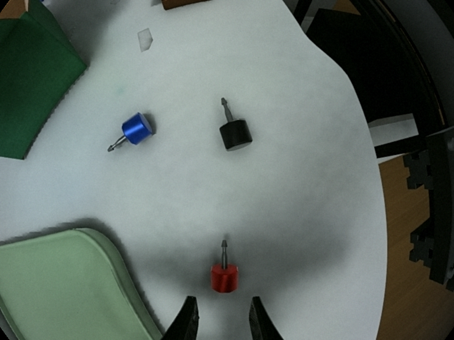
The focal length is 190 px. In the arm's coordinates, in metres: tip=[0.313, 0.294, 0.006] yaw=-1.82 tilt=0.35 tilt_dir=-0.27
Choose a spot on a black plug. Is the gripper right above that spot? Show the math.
Black plug: pixel (239, 128)
Spot straight below the gripper: (223, 284)
Gap right in the picture ≈ 0.010 m
Gap up in the picture ≈ 0.105 m
Picture right, in the arm's axes = (cos(yaw), sin(yaw)) = (cos(-1.82), sin(-1.82)) = (-0.247, -0.969)
Picture up, in the arm's axes = (-sin(yaw), cos(yaw)) = (0.969, -0.247)
Move = gap right × picture right + gap up × picture up = 0.010 × (-0.247, -0.969) + 0.105 × (0.969, -0.247) = (0.099, -0.036) m
New position = tip + move = (0.313, 0.294) + (0.099, -0.036) = (0.412, 0.258) m
Length of the move = √(0.099² + (-0.036)²) = 0.105 m
Lined up (within 0.02 m)? 0.105 ≥ 0.02, so no
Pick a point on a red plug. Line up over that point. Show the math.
Red plug: pixel (229, 271)
Spot straight below the gripper: (223, 284)
Gap right in the picture ≈ 0.004 m
Gap up in the picture ≈ 0.018 m
Picture right, in the arm's axes = (cos(yaw), sin(yaw)) = (cos(-1.82), sin(-1.82)) = (-0.247, -0.969)
Picture up, in the arm's axes = (-sin(yaw), cos(yaw)) = (0.969, -0.247)
Move = gap right × picture right + gap up × picture up = 0.004 × (-0.247, -0.969) + 0.018 × (0.969, -0.247) = (0.016, -0.008) m
New position = tip + move = (0.313, 0.294) + (0.016, -0.008) = (0.329, 0.286) m
Length of the move = √(0.016² + (-0.008)²) = 0.018 m
Already lined up (within 0.02 m)? 0.018 < 0.02, so yes
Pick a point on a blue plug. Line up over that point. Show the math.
Blue plug: pixel (131, 130)
Spot straight below the gripper: (223, 284)
Gap right in the picture ≈ -0.058 m
Gap up in the picture ≈ 0.105 m
Picture right, in the arm's axes = (cos(yaw), sin(yaw)) = (cos(-1.82), sin(-1.82)) = (-0.247, -0.969)
Picture up, in the arm's axes = (-sin(yaw), cos(yaw)) = (0.969, -0.247)
Move = gap right × picture right + gap up × picture up = -0.058 × (-0.247, -0.969) + 0.105 × (0.969, -0.247) = (0.116, 0.030) m
New position = tip + move = (0.313, 0.294) + (0.116, 0.030) = (0.429, 0.324) m
Length of the move = √(0.116² + 0.030²) = 0.120 m
Already lined up (within 0.02 m)? 0.120 ≥ 0.02, so no
